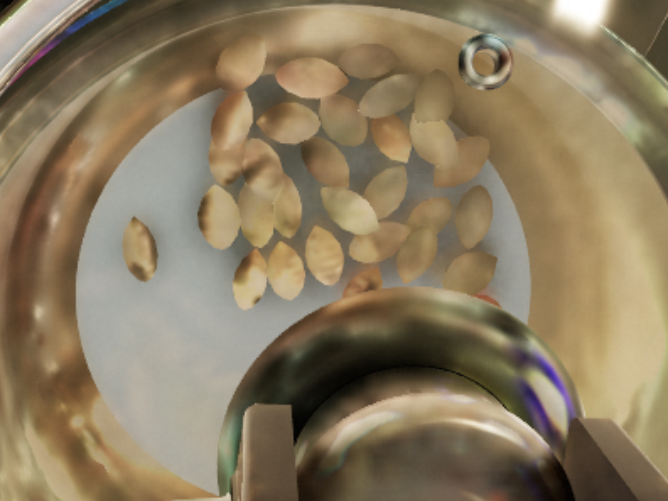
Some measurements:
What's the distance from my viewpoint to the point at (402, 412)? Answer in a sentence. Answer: Seen from the camera, the point at (402, 412) lies at a depth of 15.4 cm.
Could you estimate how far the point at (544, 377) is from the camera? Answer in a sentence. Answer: Looking through the camera, the point at (544, 377) is about 17.9 cm away.
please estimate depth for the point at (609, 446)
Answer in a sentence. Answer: Looking through the camera, the point at (609, 446) is about 15.7 cm away.
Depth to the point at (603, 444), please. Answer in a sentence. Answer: In camera coordinates, the point at (603, 444) has a depth of 15.7 cm.
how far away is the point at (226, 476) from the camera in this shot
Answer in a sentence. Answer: In camera coordinates, the point at (226, 476) has a depth of 18.0 cm.
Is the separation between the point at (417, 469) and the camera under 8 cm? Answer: nope
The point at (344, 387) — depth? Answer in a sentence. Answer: As far as I can tell, the point at (344, 387) is 17.5 cm from the camera.
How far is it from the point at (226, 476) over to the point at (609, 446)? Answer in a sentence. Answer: The estimated distance from the point at (609, 446) to the point at (226, 476) is 6.0 cm.
